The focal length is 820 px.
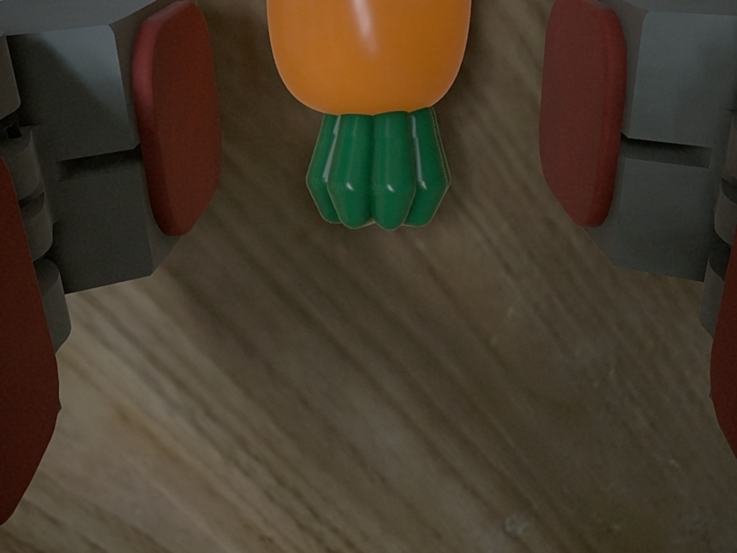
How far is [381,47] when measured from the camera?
13.4 cm

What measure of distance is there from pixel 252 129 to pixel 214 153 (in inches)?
1.49

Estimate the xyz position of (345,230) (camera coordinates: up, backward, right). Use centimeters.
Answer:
(1.0, -18.3, -0.5)

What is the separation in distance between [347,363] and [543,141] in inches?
3.16

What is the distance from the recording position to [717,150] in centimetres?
10.0

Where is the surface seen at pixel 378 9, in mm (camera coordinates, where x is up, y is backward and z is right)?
(43, -132, 2)

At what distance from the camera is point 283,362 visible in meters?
0.191

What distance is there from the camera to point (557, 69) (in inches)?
4.92

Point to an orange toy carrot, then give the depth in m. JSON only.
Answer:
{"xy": [415, 63], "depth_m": 0.137}

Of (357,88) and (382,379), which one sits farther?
(382,379)

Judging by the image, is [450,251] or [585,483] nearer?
[450,251]

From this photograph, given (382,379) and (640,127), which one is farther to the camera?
(382,379)

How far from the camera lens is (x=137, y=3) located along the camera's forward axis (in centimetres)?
11.2

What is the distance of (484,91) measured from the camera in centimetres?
17.9

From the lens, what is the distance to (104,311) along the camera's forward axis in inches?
6.98

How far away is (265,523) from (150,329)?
0.060m

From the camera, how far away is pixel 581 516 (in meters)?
0.226

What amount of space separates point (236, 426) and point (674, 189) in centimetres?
12.2
